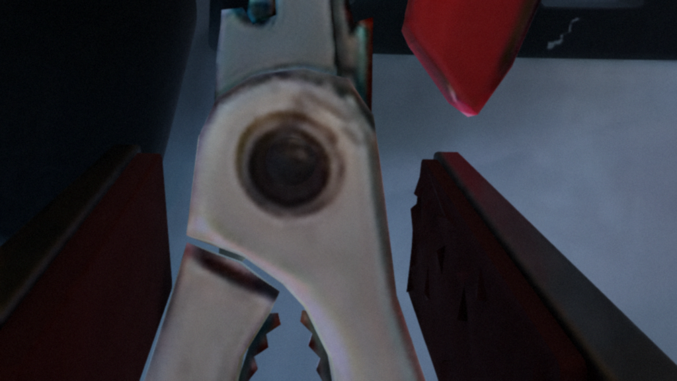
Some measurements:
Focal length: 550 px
Input: Roughly how far is the white scissors near (x=321, y=151) from pixel (x=350, y=89) in the actual scene?
Output: It comes to 1.0 centimetres.
Input: Nearer to camera: pixel (x=276, y=206), or pixel (x=506, y=303)?
Output: Pixel (x=506, y=303) is nearer.
Input: If I drew a straight line from pixel (x=271, y=127) to pixel (x=459, y=270), how long would it be?
Output: Close to 3.5 centimetres.
Input: Where along the depth axis is pixel (x=293, y=252), counting from the camera?
Output: 7.5 centimetres.
Input: How far is pixel (x=276, y=206) to pixel (x=506, y=303)?
Output: Best guess: 3.9 centimetres.
Input: Estimate the true distance between pixel (x=242, y=70) and pixel (x=293, y=252).
Output: Estimated: 2.9 centimetres.
Input: What's the camera's distance to the white scissors near (x=321, y=151)?
Output: 7.8 centimetres, roughly.
Input: Which one's nearer, pixel (x=459, y=270) or pixel (x=242, y=70)?
Output: Pixel (x=459, y=270) is nearer the lens.
